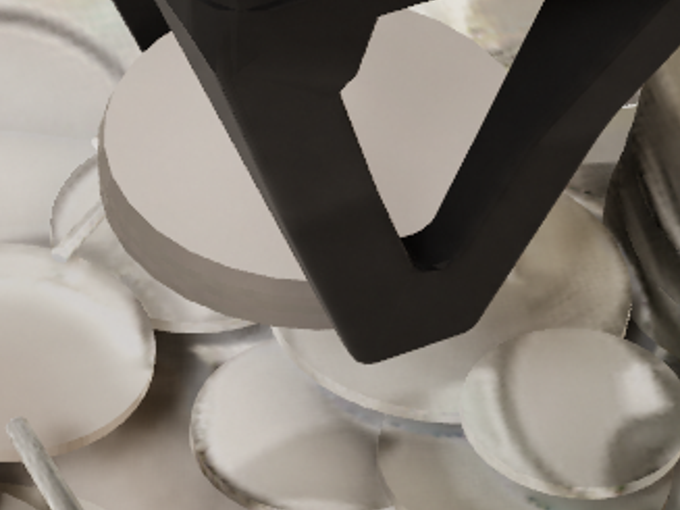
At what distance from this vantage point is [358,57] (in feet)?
1.332

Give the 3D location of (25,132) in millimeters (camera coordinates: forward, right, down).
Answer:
(565, -41, -16)

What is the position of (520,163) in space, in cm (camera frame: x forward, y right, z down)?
(44.6, 1.9, -0.9)

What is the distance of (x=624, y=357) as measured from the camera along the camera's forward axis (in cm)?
52.6

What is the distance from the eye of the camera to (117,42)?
56.7 centimetres

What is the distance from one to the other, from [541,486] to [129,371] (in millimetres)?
50

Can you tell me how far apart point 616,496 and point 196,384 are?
0.057 m

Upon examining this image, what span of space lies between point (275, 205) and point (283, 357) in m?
0.106

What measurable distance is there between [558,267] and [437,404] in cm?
3.0

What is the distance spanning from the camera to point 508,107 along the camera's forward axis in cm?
44.7

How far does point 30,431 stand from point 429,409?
5.8cm

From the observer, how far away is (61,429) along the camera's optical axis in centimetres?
50.5

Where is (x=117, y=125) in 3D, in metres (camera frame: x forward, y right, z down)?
(0.475, -0.024, -0.014)

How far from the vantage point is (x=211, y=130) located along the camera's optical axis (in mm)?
475

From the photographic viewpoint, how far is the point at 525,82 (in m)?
0.445

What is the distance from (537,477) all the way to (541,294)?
0.113 feet

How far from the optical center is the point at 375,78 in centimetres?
48.2

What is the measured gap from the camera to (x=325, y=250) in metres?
0.442
